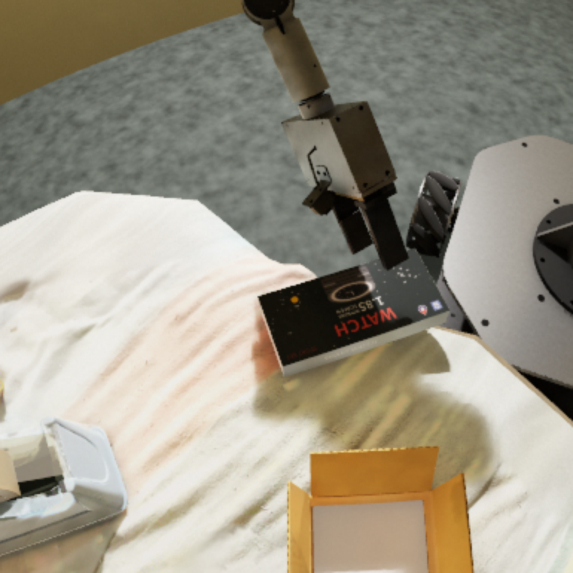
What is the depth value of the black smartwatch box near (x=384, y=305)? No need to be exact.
60 cm

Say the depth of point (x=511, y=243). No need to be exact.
84 cm

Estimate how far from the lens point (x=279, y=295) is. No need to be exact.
62 cm

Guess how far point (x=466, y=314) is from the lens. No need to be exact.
78 cm

